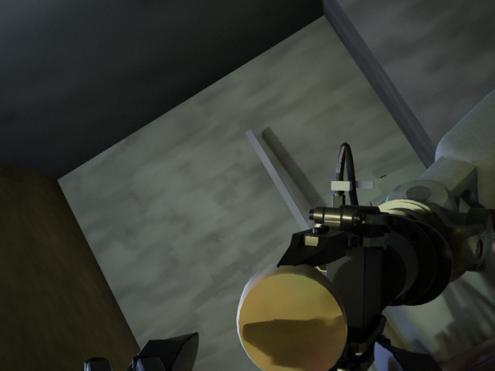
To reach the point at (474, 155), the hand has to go right.
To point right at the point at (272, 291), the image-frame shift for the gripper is up.
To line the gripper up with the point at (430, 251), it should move 11 centimetres to the right and 1 centimetre up.
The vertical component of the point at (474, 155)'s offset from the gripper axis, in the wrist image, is 8 centimetres up.
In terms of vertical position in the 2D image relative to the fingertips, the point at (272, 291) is further up.
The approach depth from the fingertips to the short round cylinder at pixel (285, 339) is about 2 centimetres.
